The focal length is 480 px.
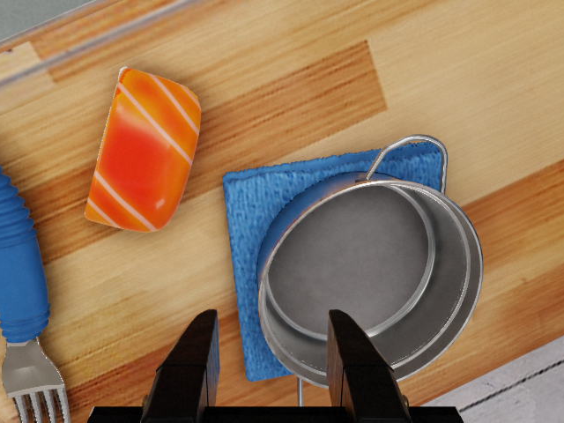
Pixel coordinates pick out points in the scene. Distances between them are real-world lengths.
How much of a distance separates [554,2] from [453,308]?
144 mm

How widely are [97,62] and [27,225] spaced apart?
6.8 cm

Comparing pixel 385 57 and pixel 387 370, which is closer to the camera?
pixel 387 370

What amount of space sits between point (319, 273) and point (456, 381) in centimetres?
12.9

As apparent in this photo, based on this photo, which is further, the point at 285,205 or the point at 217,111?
the point at 285,205

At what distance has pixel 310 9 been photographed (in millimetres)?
190

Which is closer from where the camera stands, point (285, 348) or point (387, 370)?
point (387, 370)

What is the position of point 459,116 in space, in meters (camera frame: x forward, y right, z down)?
(0.225, 0.082, -0.044)

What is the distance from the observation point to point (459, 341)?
281 millimetres

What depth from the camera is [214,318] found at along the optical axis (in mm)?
159

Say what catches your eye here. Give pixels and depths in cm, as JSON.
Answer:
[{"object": "silver metal pot", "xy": [358, 252], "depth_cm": 23.1}, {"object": "fork", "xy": [25, 308], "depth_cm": 19.3}]

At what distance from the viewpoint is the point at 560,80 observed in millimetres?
232

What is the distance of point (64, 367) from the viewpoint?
223 millimetres

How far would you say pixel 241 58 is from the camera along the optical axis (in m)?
0.191

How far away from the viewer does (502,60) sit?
0.220 metres

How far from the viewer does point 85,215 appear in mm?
179

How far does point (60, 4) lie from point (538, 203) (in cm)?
63.8

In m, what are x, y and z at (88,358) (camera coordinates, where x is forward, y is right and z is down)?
(0.224, -0.092, 0.070)
